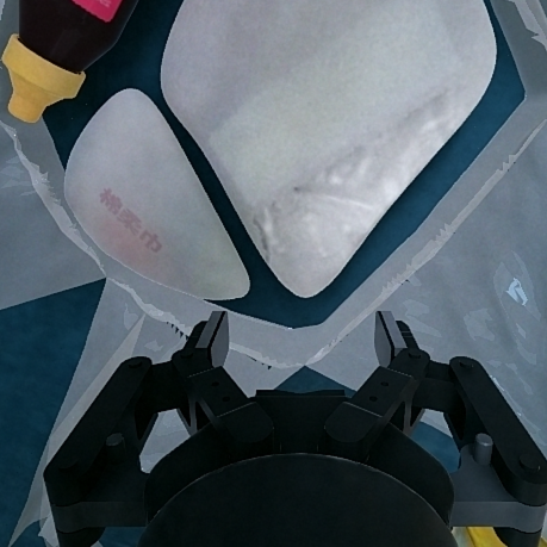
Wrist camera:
Compared with the jaws, is the white pack at x=343, y=22 on the left or the right?
Answer: right
How far laterally do the gripper fingers have to travel to be aligned with pixel x=231, y=178? [m] Just the number. Positive means right.
Answer: -0.048
Checking: how far is the white pack at x=343, y=22 from my camera right now? [m] Just the number.
Answer: 0.246
Tell me the sideways offset of pixel x=24, y=11 relative to the end effector. [m] Just the number. Count right as positive.
Answer: -0.157
Along the gripper's forward direction, how far do the fingertips have left to pixel x=231, y=178? [m] Just the number.
Answer: 0.094
